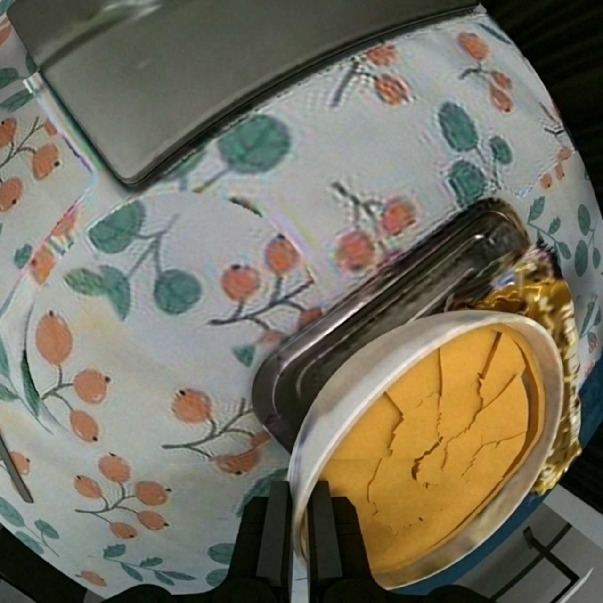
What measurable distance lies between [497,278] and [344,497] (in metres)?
0.121

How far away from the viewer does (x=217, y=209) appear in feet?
0.441

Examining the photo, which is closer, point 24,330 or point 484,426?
point 484,426

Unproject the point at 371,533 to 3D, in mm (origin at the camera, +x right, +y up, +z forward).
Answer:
(25, -84, 87)

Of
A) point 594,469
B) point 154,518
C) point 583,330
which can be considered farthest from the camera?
point 594,469

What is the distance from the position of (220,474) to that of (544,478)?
221 mm

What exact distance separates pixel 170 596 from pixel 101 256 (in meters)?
0.139

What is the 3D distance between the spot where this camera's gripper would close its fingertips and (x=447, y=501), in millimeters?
67

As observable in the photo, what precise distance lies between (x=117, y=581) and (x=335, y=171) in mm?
346

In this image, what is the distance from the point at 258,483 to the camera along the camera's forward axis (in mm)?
157

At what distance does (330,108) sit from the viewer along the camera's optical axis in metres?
0.138

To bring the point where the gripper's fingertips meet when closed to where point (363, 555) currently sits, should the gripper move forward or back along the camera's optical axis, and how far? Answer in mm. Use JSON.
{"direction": "back", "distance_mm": 22}

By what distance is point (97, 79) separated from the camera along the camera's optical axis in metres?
0.100

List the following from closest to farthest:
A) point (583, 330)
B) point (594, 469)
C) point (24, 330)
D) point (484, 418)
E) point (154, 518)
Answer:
point (484, 418) < point (24, 330) < point (154, 518) < point (583, 330) < point (594, 469)

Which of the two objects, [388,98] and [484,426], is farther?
[388,98]

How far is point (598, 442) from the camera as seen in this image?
0.331m

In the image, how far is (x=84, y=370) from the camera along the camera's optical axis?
129 millimetres

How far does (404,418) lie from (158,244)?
0.410ft

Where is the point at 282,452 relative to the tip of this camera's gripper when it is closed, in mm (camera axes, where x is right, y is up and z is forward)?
(-10, -21, 82)

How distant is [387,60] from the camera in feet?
0.460

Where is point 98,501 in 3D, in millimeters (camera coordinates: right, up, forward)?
(-131, -129, 138)

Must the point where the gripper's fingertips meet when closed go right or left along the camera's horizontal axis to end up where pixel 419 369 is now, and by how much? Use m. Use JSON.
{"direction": "right", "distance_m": 0.036}

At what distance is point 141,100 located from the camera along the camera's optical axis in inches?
4.24

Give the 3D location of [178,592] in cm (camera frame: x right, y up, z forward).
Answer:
(-10.2, -24.3, 15.8)

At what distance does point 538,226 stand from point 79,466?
353 millimetres

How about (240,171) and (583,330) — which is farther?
(583,330)

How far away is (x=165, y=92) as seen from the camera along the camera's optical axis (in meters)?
0.109
